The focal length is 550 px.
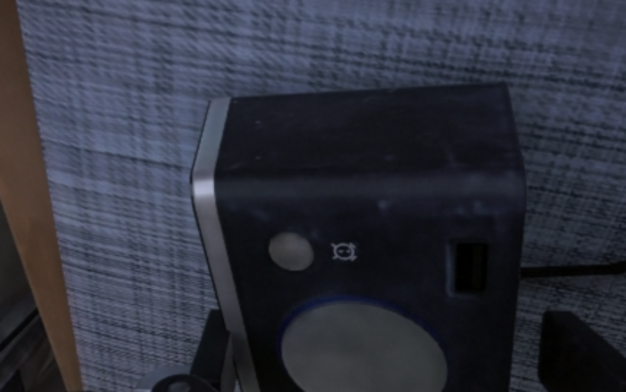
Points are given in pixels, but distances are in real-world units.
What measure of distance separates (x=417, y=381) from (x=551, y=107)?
0.280ft

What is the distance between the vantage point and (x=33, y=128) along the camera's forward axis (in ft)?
0.659

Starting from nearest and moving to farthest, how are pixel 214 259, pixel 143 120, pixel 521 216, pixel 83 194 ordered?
1. pixel 521 216
2. pixel 214 259
3. pixel 143 120
4. pixel 83 194

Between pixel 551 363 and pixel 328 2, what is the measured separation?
0.379 ft

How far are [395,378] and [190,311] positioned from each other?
0.123 meters

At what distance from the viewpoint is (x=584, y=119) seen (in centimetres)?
16.0

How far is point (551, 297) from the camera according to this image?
0.640ft

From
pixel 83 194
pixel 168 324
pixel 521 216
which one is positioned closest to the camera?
pixel 521 216

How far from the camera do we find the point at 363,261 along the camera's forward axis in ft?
0.392

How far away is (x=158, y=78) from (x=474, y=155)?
109 millimetres

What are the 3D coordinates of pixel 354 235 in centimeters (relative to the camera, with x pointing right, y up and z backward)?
(0.9, -0.8, -11.6)

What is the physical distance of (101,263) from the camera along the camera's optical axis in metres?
0.226

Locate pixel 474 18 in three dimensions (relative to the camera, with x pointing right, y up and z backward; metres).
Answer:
(0.043, 0.048, -0.152)

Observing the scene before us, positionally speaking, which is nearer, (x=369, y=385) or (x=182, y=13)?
(x=369, y=385)

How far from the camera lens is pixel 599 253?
0.599 feet

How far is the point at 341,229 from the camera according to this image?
0.381 ft

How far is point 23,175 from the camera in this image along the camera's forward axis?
21.4 centimetres

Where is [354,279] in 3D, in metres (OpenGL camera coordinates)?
(0.009, -0.018, -0.123)

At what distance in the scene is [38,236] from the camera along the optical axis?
230mm

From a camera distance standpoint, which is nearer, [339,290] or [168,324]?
[339,290]

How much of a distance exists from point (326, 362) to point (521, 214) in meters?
0.058

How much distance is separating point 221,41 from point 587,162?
114mm

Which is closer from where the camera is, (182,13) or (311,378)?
(311,378)
